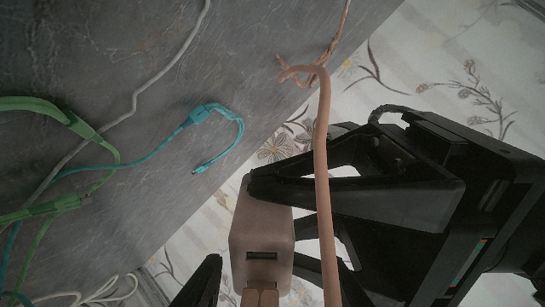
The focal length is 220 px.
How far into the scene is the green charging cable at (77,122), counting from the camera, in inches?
around 5.4 in

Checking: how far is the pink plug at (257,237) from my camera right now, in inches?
around 3.2 in

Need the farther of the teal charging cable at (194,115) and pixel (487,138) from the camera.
the teal charging cable at (194,115)

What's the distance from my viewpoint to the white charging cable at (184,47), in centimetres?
around 16.5 cm

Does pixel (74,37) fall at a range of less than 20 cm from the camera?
yes

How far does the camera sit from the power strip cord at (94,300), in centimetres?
around 57.8 cm

